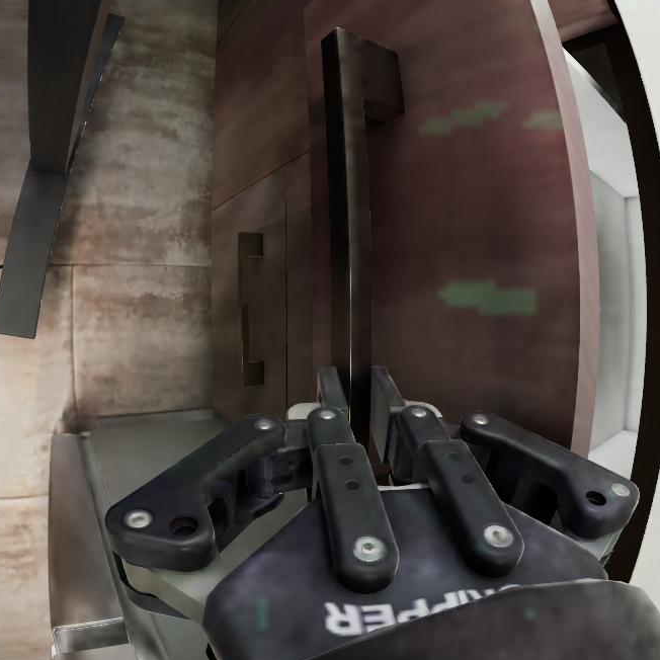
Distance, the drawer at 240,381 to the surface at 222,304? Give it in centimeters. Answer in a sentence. The real-world distance between the drawer at 240,381 and the surface at 222,304 is approximately 19.9 cm.
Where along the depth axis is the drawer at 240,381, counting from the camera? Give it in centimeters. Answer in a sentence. Looking through the camera, the drawer at 240,381 is about 61.0 cm away.
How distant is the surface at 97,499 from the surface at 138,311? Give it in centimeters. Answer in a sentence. The actual distance between the surface at 138,311 and the surface at 97,499 is close to 46.4 cm.
